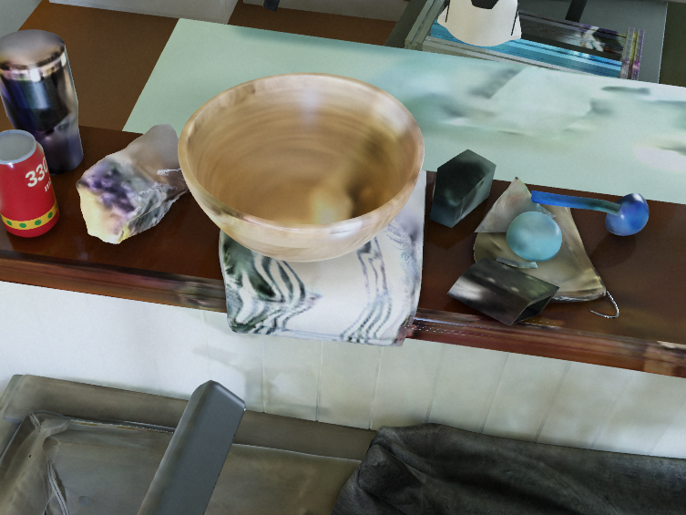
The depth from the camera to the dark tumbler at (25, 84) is 36.6 inches.
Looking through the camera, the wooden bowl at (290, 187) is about 40.7 inches away.
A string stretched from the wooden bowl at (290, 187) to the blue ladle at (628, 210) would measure 16.6 inches.
